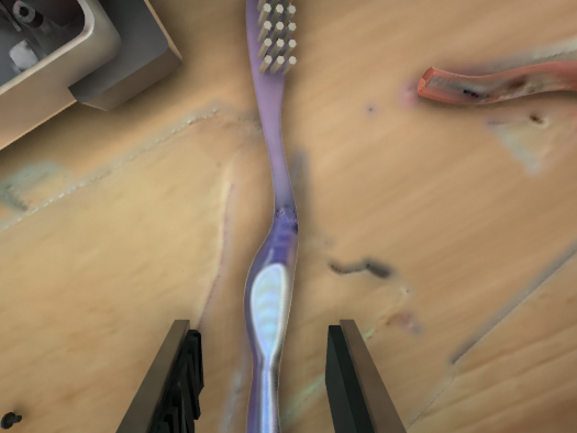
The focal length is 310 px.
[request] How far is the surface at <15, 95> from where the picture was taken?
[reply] 6.0 centimeters
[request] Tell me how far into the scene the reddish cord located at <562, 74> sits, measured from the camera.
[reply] 8.2 centimeters
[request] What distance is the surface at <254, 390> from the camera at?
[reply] 9.3 centimeters
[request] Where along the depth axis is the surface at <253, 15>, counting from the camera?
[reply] 7.7 centimeters
